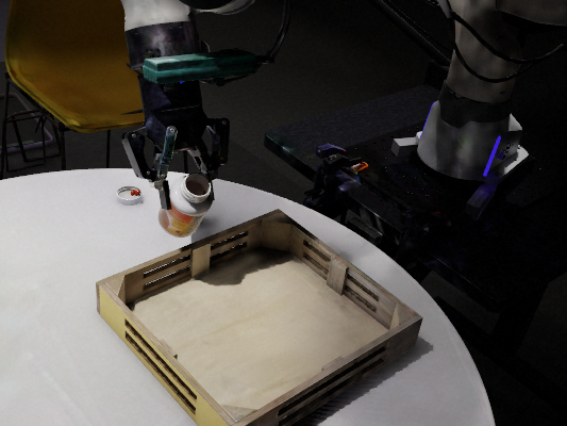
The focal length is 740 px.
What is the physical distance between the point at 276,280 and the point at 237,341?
13.2 centimetres

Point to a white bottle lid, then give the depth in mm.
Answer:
(122, 191), 1167 mm

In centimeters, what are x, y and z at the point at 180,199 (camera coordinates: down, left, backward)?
(-1.6, 12.8, -92.2)

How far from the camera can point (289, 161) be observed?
139.2 cm

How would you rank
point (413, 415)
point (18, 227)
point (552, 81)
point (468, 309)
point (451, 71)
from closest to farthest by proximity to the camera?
point (413, 415) → point (18, 227) → point (451, 71) → point (552, 81) → point (468, 309)

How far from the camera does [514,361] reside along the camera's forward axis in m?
2.167

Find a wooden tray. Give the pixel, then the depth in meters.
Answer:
(276,325), 0.957 meters

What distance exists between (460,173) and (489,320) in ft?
4.916

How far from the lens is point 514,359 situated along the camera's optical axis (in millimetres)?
2175

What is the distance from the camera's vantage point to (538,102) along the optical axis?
1726mm

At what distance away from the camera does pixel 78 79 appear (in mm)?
2220

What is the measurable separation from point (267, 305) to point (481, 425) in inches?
12.07

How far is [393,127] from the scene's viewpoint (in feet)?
5.003

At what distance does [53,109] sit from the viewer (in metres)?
1.976

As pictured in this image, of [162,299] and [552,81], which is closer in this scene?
[162,299]

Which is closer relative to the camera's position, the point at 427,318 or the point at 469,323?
the point at 427,318

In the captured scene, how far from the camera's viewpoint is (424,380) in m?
0.909

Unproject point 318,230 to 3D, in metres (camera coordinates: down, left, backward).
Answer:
(0.027, -0.054, -1.143)

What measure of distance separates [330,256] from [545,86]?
1.044 m
